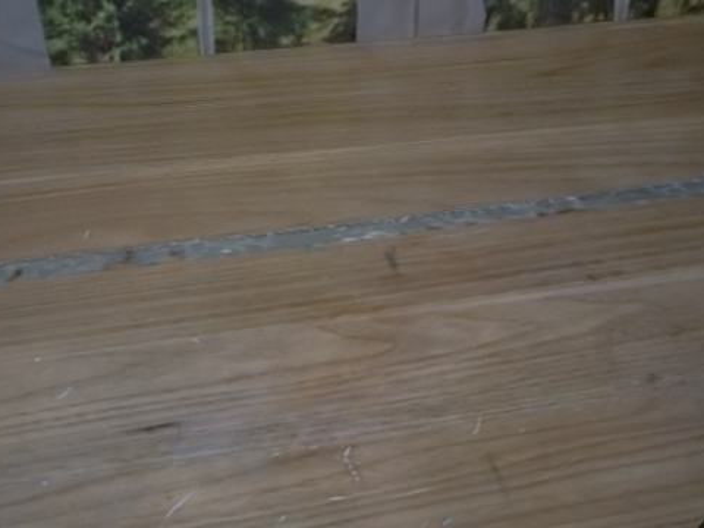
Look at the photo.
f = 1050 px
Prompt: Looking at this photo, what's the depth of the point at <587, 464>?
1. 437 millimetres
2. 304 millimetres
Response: 1.

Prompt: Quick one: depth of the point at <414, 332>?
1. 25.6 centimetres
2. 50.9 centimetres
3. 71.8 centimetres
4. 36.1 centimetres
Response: 2.

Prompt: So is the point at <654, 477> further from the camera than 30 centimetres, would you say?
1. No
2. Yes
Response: 2.

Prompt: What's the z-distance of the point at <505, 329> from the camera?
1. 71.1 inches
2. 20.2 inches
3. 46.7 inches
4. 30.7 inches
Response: 2.

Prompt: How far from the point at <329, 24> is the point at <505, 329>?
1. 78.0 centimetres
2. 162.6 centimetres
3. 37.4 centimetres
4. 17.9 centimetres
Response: 3.

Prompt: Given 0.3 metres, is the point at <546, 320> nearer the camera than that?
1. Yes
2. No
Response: 2.

